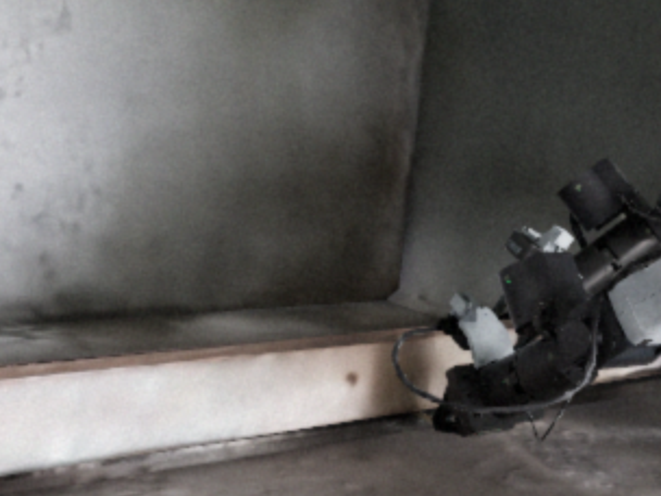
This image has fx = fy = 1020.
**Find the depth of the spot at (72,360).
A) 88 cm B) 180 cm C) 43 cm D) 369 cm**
A)

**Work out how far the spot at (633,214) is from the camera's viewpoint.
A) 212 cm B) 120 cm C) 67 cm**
B)

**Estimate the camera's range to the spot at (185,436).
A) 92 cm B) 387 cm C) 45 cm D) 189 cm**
A)

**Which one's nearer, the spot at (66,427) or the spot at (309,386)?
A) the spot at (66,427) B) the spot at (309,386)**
A)

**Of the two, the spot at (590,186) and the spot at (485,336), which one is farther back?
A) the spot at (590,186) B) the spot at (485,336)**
A)

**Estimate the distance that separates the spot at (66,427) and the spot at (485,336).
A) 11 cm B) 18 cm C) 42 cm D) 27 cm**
C)

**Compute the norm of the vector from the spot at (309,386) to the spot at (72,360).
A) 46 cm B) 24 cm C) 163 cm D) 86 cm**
B)

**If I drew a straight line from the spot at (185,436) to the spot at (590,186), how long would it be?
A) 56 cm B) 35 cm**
A)

